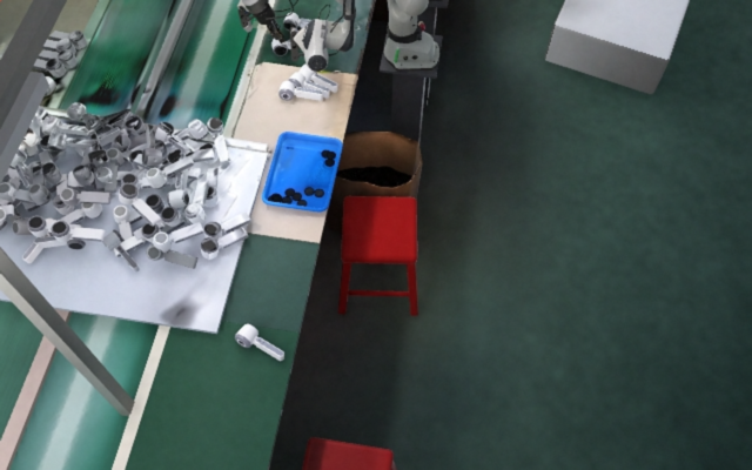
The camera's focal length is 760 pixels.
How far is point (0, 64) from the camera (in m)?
1.48
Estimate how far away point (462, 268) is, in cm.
346.4
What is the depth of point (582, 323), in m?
3.33
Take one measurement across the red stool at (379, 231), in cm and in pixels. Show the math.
Physical span ≈ 43.2 cm
Edges: (378, 295), (380, 196)
Span in the image = √((380 − 378)² + (295 − 196)²) = 99 px
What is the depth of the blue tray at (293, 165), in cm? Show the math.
Physical span ≈ 24.4 cm
Edges: (271, 164), (334, 179)
Span in the image = √((334 − 271)² + (179 − 164)²) = 65 px
Distance from the camera = focal length × physical span / span in the image = 760 × 24.4 / 65 = 285.3 cm
